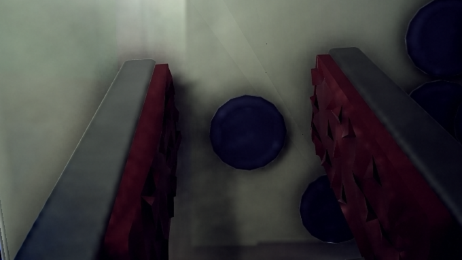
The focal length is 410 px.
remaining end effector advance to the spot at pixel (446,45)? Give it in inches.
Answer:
about 0.3 in
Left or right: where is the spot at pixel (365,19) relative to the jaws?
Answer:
right
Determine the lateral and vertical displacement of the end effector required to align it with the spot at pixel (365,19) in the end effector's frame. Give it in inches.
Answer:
right: 1.0 in and up: 0.4 in
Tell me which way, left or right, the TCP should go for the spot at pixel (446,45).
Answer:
right
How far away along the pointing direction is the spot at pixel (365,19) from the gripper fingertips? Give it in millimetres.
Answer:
about 12 mm
